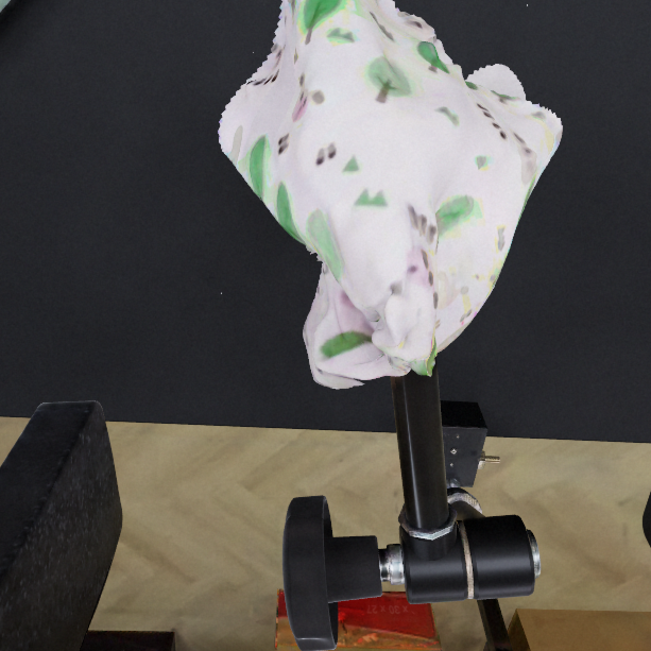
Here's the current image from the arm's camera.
[request] Let me know the depth of the white patterned cloth seen at <409, 225>.
[reply] 146 mm.
[request] Let me know the depth of the black articulated arm stand seen at <440, 569>.
[reply] 290 mm.
[request] Let me know the depth of pixel <337, 62>.
[reply] 166 mm.
[request] Let me know the depth of pixel <39, 297>.
[reply] 480 mm.
[request] Let me know the depth of pixel <637, 305>.
[reply] 497 mm.
[request] Let me know the depth of pixel <641, 14>.
[reply] 395 mm.
